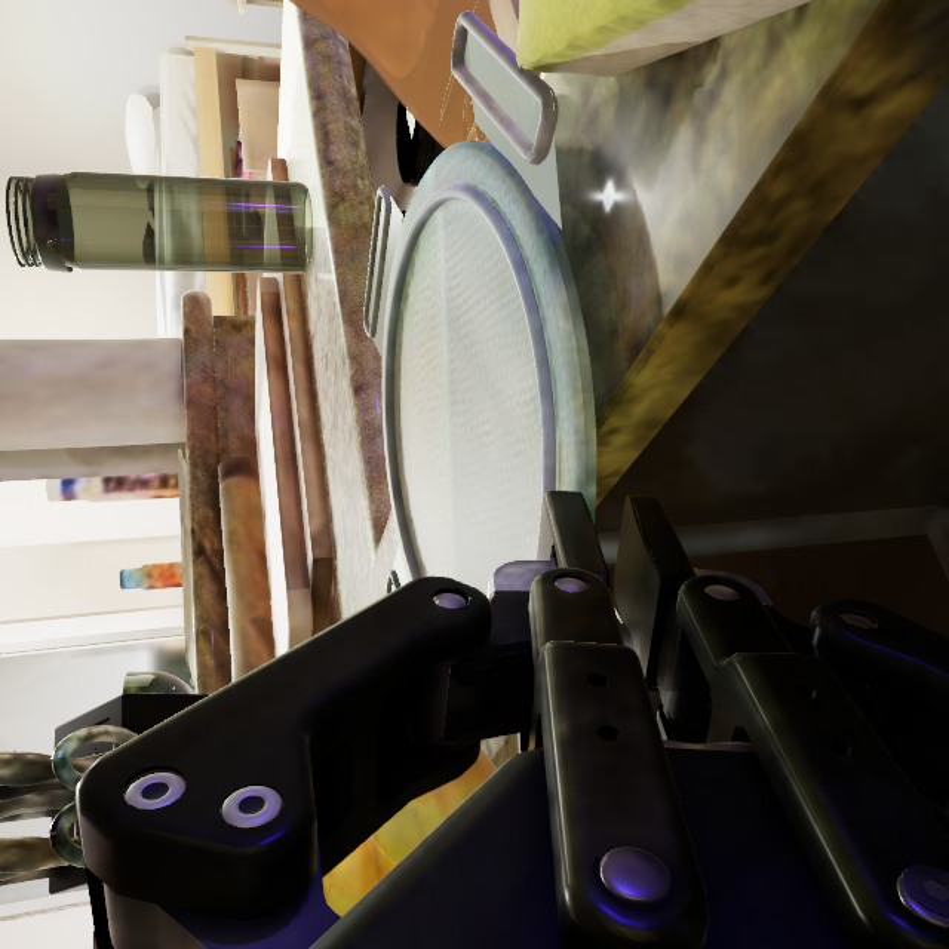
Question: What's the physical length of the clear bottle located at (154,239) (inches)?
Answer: About 8.0 inches.

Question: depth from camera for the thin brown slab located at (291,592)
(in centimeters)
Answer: That's 62.7 centimeters.

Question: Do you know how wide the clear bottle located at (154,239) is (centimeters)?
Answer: My estimate is 6.7 centimeters.

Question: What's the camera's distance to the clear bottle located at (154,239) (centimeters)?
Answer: Estimated at 59.4 centimeters.

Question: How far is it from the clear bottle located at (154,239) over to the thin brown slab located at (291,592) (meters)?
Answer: Best guess: 0.273 meters.

